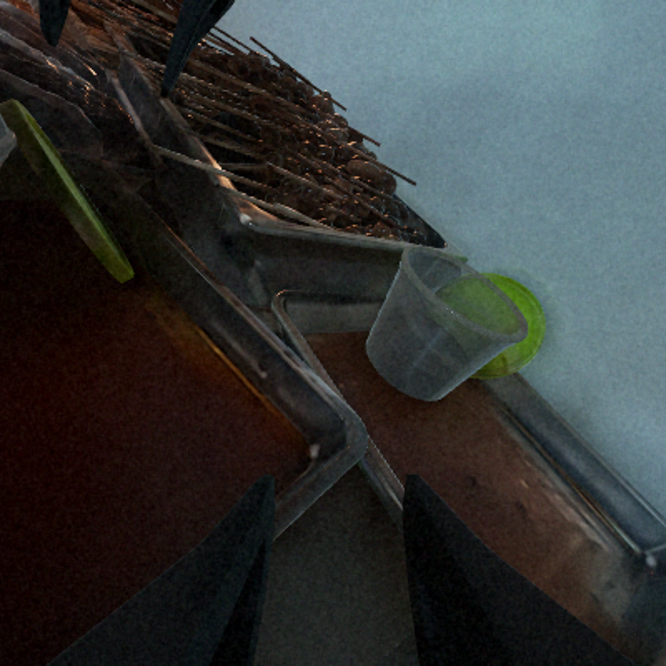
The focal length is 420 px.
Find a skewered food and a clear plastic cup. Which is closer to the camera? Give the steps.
Skewered food: at (240, 70), depth ~ 50.3 cm
Clear plastic cup: at (457, 330), depth ~ 33.9 cm
Comparison: 33.9 < 50.3
Answer: clear plastic cup
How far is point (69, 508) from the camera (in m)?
0.194
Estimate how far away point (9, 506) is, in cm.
18.4
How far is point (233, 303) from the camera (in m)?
0.317
